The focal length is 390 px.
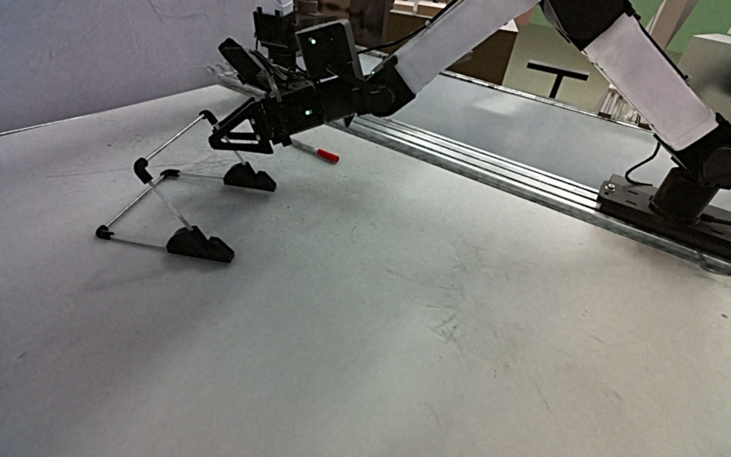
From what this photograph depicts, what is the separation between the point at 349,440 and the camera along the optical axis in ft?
1.021

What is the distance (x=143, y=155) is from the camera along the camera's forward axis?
2.084 ft

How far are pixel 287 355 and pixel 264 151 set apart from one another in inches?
10.77

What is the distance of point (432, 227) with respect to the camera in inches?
21.97

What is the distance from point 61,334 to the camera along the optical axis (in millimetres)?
359

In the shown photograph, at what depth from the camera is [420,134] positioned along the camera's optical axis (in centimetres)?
79.2

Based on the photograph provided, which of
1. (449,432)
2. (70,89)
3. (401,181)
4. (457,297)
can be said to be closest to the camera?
(449,432)

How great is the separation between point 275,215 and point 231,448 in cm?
30.7

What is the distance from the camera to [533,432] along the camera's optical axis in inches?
13.09

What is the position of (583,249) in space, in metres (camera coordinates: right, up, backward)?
(0.309, -0.030, -0.554)

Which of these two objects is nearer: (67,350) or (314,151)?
(67,350)

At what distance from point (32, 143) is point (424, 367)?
0.697 meters

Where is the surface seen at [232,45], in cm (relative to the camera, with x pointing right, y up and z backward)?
(-17.1, 23.5, -50.2)

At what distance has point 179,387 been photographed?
1.087 ft

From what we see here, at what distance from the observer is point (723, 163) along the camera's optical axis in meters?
0.494

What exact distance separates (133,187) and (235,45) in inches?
9.74

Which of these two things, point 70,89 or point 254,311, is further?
point 70,89
